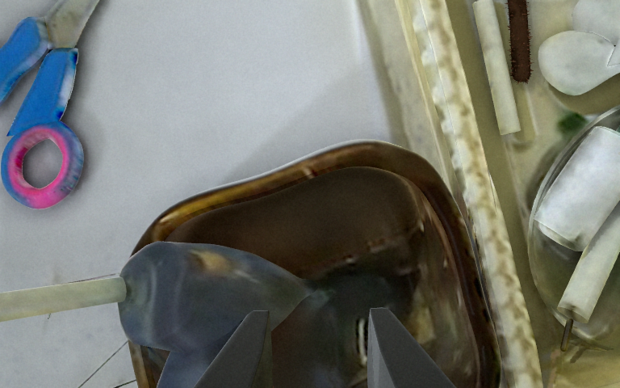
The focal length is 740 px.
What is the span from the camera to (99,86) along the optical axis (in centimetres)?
31.8

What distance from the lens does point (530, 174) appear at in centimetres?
32.1

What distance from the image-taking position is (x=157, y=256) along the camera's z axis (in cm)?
23.2

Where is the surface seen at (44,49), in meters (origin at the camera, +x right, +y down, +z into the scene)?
(-0.112, -0.061, 0.310)

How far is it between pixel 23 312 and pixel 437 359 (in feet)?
0.563

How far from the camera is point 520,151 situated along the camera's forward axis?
320 millimetres

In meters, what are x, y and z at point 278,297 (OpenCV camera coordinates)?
(-0.012, 0.037, 0.266)

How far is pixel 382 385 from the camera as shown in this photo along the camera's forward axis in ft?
0.316

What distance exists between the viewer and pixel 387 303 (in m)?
0.320

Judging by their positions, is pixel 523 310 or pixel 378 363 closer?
pixel 378 363

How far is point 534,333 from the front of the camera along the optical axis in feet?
1.077

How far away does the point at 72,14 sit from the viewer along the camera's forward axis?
1.016ft

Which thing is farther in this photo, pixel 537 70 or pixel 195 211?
pixel 537 70

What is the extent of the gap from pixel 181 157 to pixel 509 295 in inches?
5.89

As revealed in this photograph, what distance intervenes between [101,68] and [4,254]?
3.66 inches

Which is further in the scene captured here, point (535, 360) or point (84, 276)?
point (84, 276)

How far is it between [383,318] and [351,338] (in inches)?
8.59
